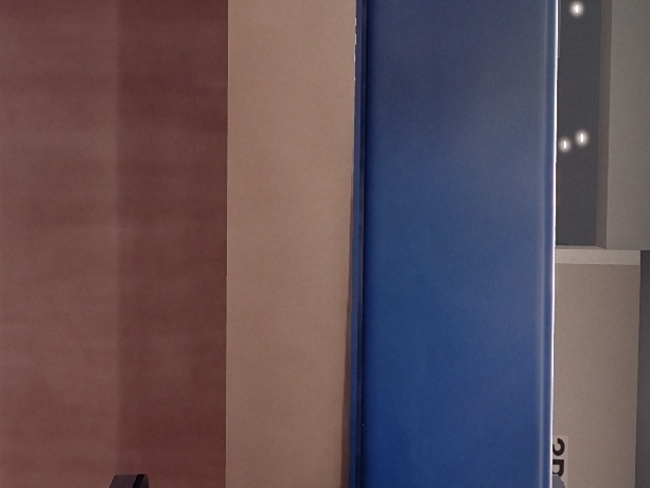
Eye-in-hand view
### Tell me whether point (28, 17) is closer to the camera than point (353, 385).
No.

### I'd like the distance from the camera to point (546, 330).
159 millimeters.

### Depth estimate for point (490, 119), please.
160 millimeters.

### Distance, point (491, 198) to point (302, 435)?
56 millimeters.

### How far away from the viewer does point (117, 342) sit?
606 millimeters.

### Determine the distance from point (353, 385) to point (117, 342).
466 millimeters.

